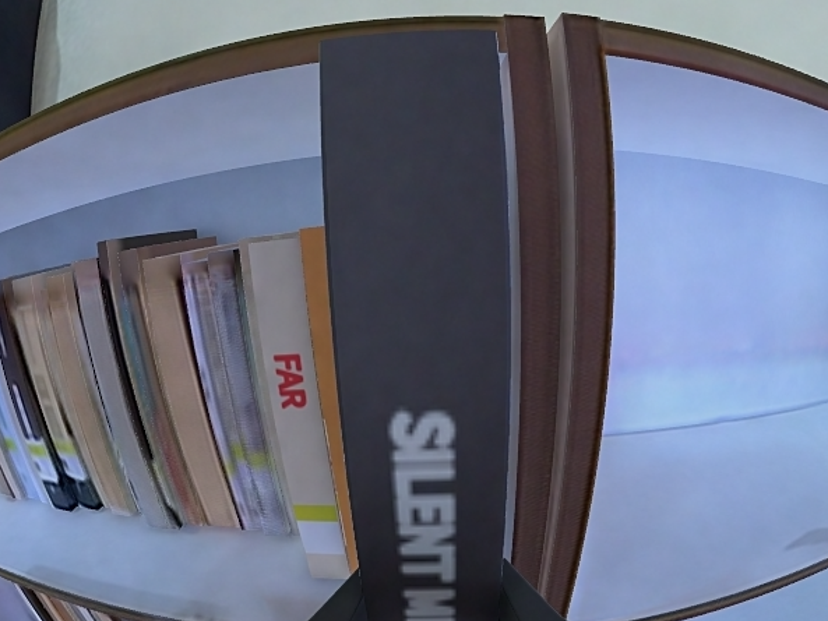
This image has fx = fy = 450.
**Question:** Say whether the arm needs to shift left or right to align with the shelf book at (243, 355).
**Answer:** left

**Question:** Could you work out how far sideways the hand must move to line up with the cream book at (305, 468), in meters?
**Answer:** 0.069 m to the left

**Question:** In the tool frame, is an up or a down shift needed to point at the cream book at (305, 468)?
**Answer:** down

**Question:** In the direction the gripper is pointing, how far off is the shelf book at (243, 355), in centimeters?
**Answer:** ~16.5 cm

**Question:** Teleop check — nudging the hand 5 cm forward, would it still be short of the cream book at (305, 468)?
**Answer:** yes

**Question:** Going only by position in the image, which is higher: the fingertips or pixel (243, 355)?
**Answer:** pixel (243, 355)

